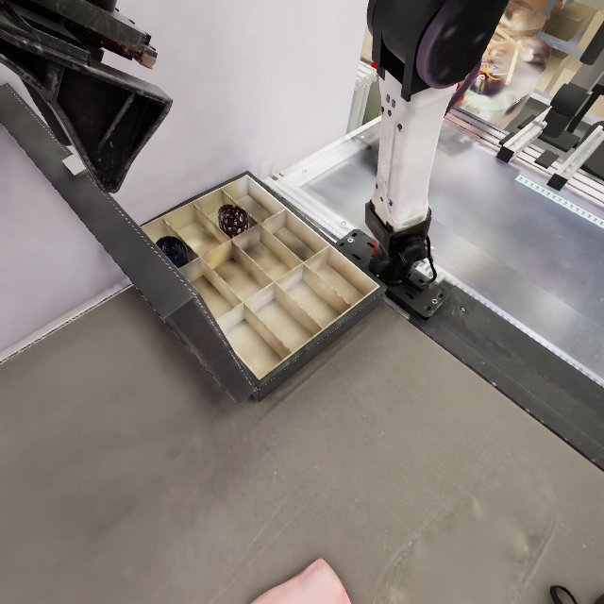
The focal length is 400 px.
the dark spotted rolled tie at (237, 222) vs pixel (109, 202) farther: the dark spotted rolled tie at (237, 222)
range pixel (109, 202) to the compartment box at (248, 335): 31 centimeters
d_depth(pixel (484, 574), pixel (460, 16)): 15 centimeters
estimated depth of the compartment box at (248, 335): 58 centimeters
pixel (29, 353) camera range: 54 centimeters
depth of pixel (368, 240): 69 centimeters
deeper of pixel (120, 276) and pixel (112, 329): pixel (120, 276)
